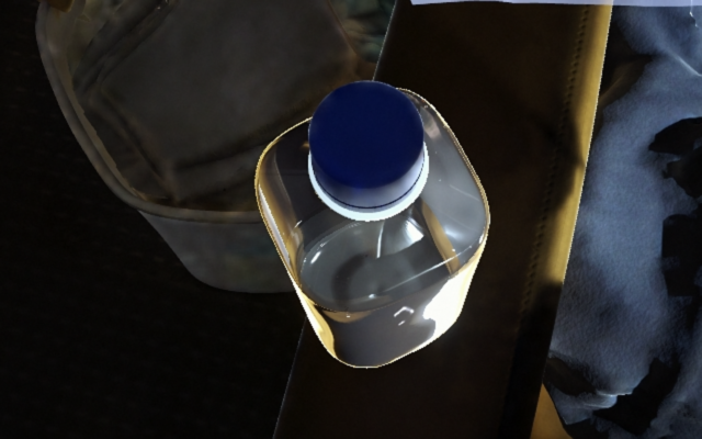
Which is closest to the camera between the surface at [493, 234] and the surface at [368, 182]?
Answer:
the surface at [368, 182]
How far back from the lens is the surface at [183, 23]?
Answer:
85.1 cm
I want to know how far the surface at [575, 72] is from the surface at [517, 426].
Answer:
16.7 cm
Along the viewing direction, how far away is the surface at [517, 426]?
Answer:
37.8 cm
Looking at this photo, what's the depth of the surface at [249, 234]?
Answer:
85.3 cm
